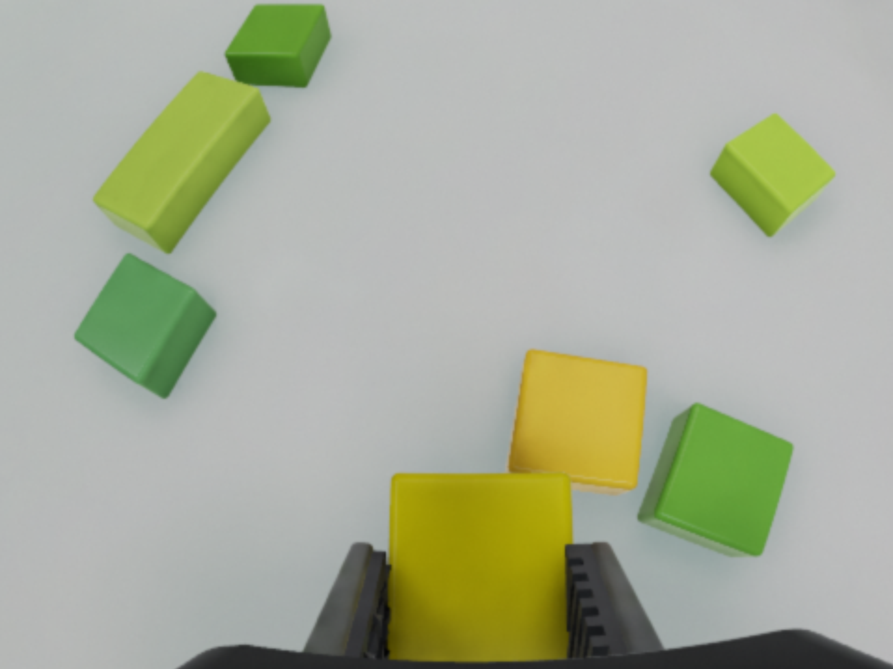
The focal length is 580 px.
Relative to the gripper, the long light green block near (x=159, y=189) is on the left.
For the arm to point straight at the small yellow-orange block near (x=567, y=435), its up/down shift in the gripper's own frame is 0.6 inches up.
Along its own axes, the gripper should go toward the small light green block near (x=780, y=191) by 3.5 inches to the right and 2.8 inches up.
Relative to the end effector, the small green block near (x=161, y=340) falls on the left.
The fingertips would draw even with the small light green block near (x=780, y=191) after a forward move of 3.0 inches.
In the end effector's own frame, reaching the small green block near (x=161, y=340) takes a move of 3.1 inches to the left, 1.3 inches up and 2.0 inches forward.
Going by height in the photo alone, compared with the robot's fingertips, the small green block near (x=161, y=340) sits higher.
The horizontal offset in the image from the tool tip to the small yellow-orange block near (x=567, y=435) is 0.8 inches to the right.
